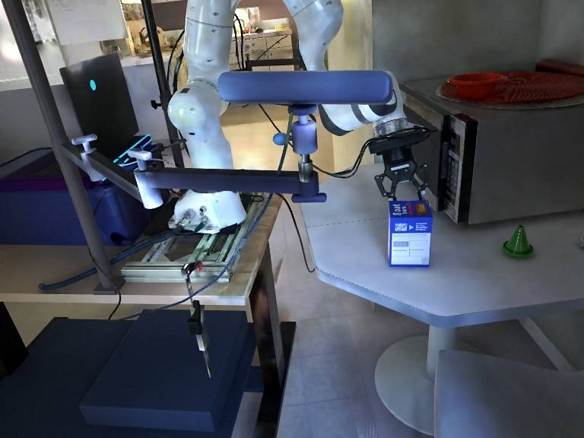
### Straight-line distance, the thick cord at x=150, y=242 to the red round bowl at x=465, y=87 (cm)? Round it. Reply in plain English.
Taking depth into account, the thick cord at x=150, y=242 and the red round bowl at x=465, y=87 are 93 cm apart.

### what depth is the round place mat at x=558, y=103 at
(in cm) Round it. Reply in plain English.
From the viewpoint of this photo, the round place mat at x=558, y=103 is 107 cm away.

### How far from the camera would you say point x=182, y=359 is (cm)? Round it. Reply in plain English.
Point x=182, y=359 appears at a camera distance of 152 cm.

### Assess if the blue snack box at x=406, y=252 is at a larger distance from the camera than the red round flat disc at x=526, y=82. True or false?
False

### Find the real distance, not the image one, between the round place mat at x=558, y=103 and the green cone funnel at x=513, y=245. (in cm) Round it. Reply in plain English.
The round place mat at x=558, y=103 and the green cone funnel at x=513, y=245 are 37 cm apart.

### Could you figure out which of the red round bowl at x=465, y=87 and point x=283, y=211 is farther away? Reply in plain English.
Ranking the red round bowl at x=465, y=87 and point x=283, y=211 by depth, the farther comes out as point x=283, y=211.

